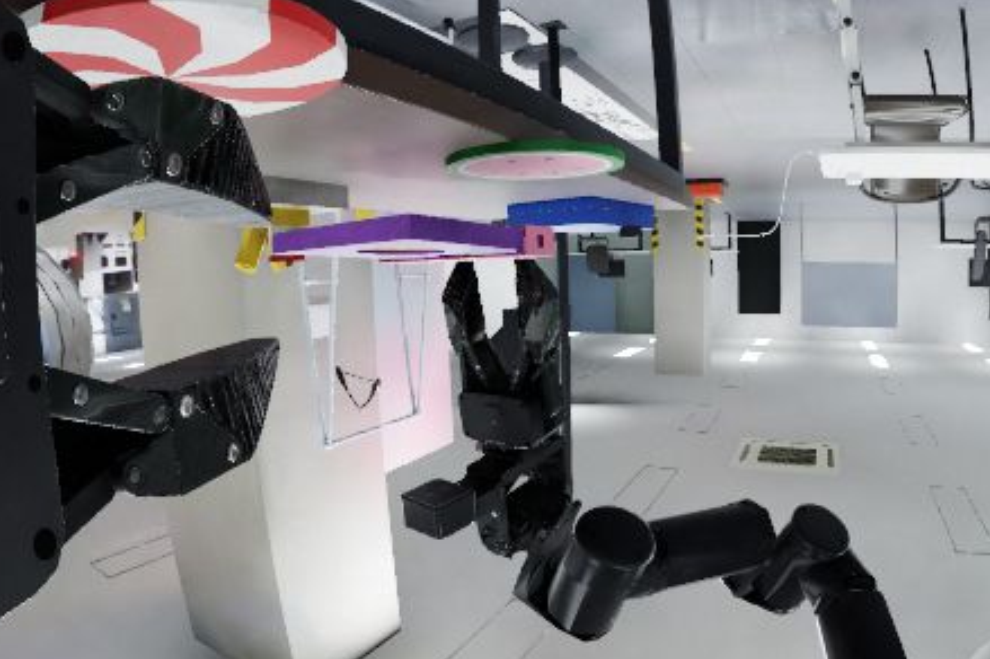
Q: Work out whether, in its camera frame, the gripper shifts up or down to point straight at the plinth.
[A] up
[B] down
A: A
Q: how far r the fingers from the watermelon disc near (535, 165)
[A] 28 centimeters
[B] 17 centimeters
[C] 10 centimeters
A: A
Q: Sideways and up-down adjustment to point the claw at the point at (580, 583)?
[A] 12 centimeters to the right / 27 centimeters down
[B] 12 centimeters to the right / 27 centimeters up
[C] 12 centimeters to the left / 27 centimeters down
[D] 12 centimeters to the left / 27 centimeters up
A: A
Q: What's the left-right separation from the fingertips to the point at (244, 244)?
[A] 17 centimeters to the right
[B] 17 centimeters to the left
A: B
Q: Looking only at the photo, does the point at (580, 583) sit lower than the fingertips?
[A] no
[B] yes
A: B
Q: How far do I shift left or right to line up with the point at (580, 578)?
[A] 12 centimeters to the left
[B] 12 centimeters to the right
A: B
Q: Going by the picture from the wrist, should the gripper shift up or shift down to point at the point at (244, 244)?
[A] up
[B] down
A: A
